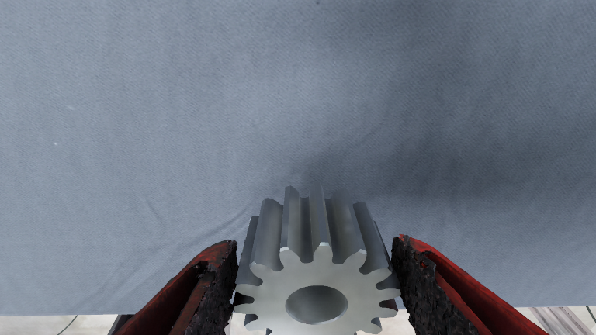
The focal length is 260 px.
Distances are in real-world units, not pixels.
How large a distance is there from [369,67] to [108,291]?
0.212 metres

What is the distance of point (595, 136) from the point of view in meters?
0.125

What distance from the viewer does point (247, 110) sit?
0.118m

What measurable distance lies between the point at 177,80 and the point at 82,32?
37 mm

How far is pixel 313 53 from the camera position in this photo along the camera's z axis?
10.7cm

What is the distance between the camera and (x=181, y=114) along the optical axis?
11.9 centimetres

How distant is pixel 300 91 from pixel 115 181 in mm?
106

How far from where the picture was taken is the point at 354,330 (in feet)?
0.232

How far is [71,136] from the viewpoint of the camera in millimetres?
123

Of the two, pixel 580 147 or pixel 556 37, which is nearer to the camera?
pixel 556 37

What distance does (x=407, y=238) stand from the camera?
70mm

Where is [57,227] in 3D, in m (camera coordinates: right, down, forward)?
(-0.138, 0.034, 0.150)

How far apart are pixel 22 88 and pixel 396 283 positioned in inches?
6.40

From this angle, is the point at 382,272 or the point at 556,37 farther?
the point at 556,37

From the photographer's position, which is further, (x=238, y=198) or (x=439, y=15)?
(x=238, y=198)

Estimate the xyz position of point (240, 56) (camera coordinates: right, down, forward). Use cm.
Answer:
(-2.3, -4.5, 10.7)

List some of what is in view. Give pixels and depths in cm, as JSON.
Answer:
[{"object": "planetary gear", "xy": [337, 240], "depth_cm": 6.5}]

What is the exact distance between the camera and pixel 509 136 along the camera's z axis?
12.5 centimetres
